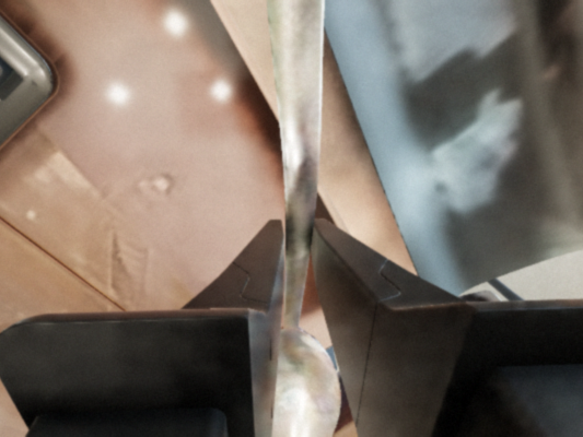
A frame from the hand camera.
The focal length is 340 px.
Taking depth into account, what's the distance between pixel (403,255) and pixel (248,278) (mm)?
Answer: I'd say 165 millimeters.
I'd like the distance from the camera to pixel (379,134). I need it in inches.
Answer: Maybe 6.5 inches.
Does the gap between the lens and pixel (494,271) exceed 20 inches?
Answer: no
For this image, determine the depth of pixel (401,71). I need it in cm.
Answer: Approximately 16.1 centimeters.
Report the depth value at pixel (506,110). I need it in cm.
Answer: It's roughly 17.2 centimeters from the lens.
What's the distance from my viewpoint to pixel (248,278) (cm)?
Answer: It's 7.1 centimeters away.
